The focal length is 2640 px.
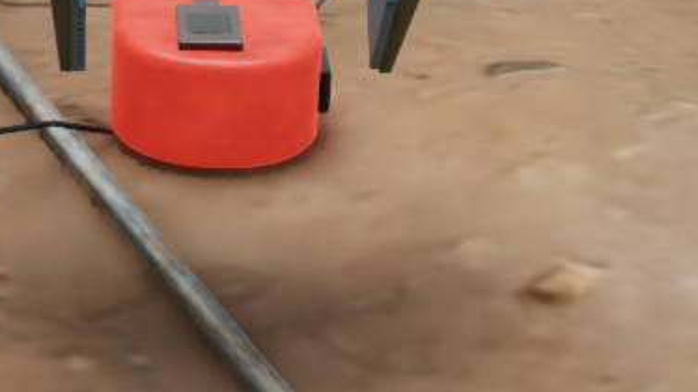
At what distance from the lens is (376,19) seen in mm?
777

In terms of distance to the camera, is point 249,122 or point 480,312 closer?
point 480,312

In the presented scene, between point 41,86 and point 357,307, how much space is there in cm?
18.7

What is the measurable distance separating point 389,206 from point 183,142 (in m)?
0.067

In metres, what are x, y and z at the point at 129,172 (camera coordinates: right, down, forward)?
(-0.067, -0.007, 0.813)

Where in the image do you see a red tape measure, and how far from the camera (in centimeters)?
(252, 73), 80.2 centimeters

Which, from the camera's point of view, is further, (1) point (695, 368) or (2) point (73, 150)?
(2) point (73, 150)

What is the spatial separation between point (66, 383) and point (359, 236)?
0.122 meters

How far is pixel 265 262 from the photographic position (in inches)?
29.81

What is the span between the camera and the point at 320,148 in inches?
32.92

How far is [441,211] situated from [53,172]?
0.120 m

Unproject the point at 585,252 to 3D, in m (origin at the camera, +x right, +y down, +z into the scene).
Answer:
(0.069, 0.017, 0.770)

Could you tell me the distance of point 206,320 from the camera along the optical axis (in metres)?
0.711

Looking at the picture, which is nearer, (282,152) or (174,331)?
(174,331)

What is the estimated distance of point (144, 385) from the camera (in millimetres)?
689

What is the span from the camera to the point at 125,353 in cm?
70.3

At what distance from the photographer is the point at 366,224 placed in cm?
78.4

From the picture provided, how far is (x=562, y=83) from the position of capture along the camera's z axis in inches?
34.25
